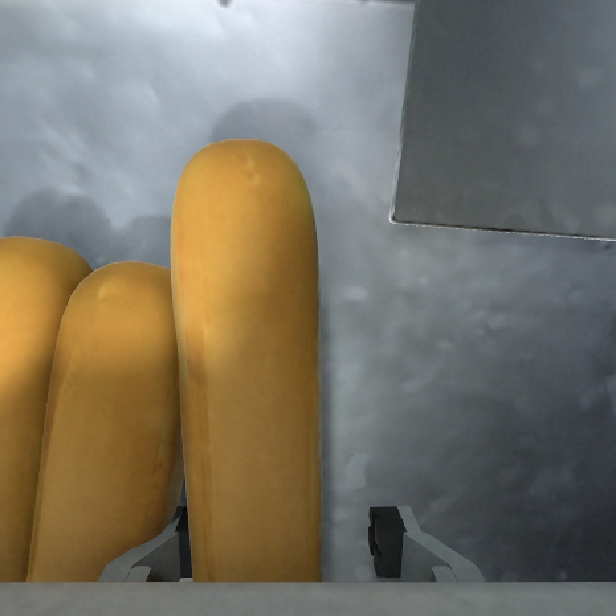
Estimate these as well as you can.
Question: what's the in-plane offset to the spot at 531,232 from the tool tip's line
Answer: 84mm to the right, 107mm up

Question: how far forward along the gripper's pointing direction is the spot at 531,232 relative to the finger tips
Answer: around 8mm

